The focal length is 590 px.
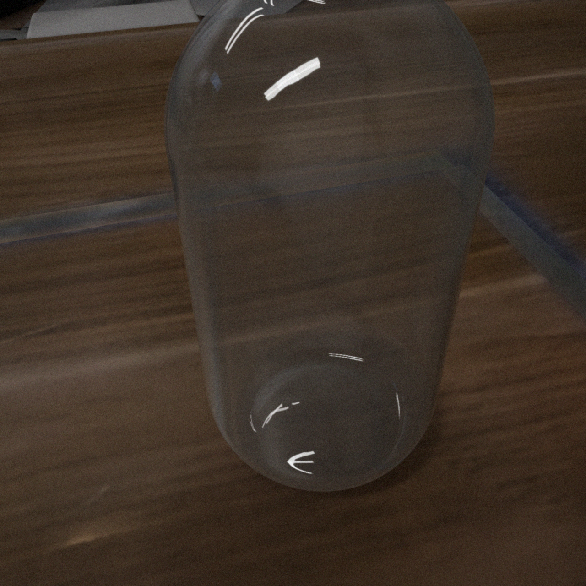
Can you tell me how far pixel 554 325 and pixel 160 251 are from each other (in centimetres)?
14.9

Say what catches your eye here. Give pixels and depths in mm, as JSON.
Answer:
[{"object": "clear bottle", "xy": [365, 121], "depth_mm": 86}]

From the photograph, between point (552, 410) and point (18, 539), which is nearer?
point (18, 539)

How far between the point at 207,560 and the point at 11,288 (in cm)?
13.2

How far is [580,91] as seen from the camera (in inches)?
13.76

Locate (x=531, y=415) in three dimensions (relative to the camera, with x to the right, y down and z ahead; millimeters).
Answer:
(70, 36, 174)

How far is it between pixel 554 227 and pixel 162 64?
274 mm

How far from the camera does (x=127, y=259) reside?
0.767 feet

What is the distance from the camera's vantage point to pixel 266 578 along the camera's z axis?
0.140 meters

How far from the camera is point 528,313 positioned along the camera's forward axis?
20.7 cm

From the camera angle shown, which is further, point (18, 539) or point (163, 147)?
point (163, 147)

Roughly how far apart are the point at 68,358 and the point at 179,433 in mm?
50

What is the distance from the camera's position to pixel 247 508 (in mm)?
153

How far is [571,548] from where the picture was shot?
144mm

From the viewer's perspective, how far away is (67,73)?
1.261 feet

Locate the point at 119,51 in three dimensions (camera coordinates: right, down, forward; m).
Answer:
(-0.120, -0.167, 0.413)

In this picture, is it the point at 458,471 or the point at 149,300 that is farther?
the point at 149,300

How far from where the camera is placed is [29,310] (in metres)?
0.212
